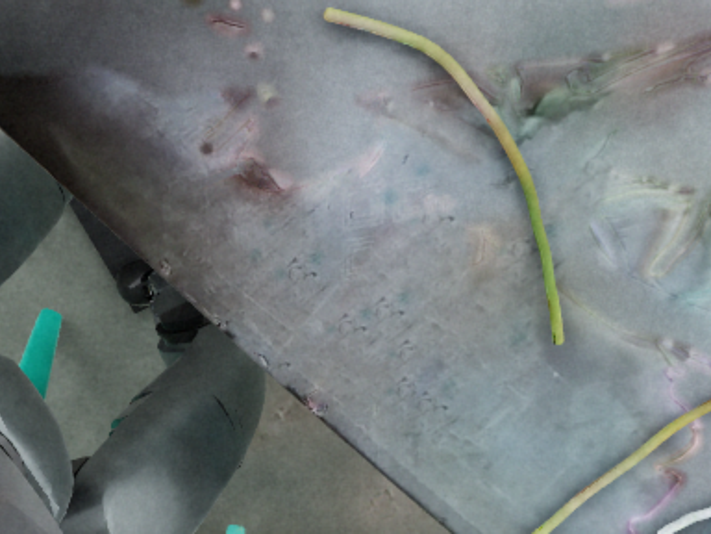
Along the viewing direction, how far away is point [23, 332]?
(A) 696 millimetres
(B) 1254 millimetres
(B)
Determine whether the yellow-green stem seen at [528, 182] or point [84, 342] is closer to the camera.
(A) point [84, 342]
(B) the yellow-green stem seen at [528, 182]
(B)
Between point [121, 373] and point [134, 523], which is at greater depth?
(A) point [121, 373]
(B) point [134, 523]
(A)
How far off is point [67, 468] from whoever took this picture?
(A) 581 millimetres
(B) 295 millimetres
(A)
